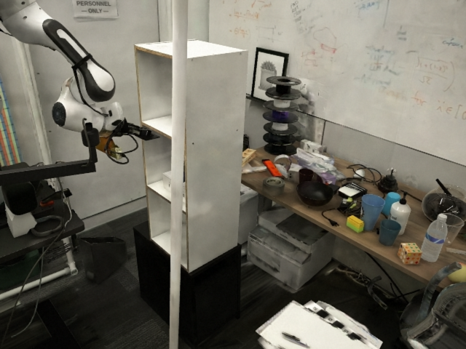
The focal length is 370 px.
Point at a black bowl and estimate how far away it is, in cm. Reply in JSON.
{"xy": [312, 195], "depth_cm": 179.4}
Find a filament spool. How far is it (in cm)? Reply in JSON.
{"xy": [285, 102], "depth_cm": 209.0}
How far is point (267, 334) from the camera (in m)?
1.173
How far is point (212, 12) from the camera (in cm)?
265.0
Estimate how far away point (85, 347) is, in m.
1.833
